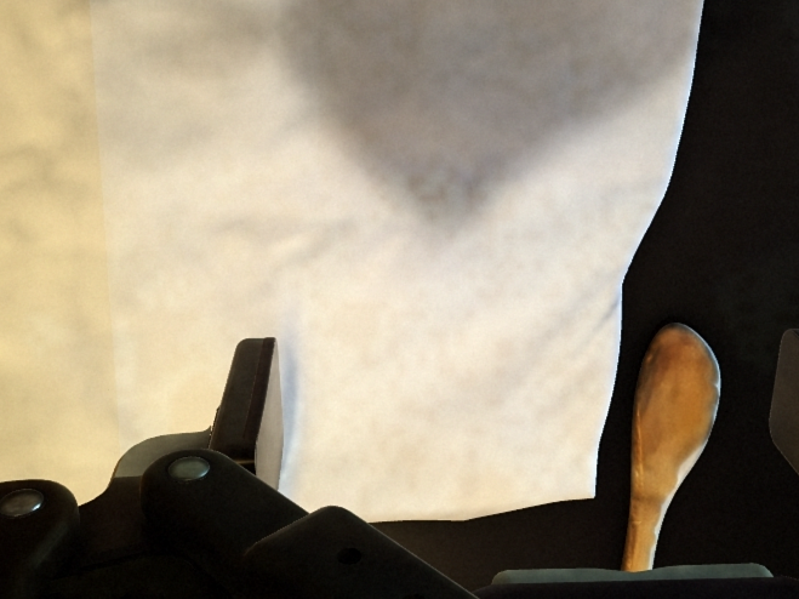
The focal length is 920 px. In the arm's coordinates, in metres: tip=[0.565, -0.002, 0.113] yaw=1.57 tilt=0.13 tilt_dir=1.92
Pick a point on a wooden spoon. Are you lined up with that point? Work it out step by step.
Wooden spoon: pixel (661, 411)
Where the gripper would land: (368, 153)
Offset right in the image ≈ 0.131 m
Offset up in the image ≈ -0.125 m
Image right, in the arm's axes = (cos(yaw), sin(yaw)) = (cos(1.57), sin(1.57)) = (0.001, 1.000)
Image up, in the arm's axes = (-sin(yaw), cos(yaw)) = (-1.000, 0.001)
Move = offset right × image right + offset up × image up = 0.131 × (0.001, 1.000) + (-0.125) × (-1.000, 0.001) = (0.125, 0.131) m
Target = tip + move = (0.565, -0.002) + (0.125, 0.131) = (0.690, 0.129) m
Distance to move = √(0.125² + 0.131²) = 0.181 m
Lined up (within 0.02 m)? 0.181 ≥ 0.02, so no
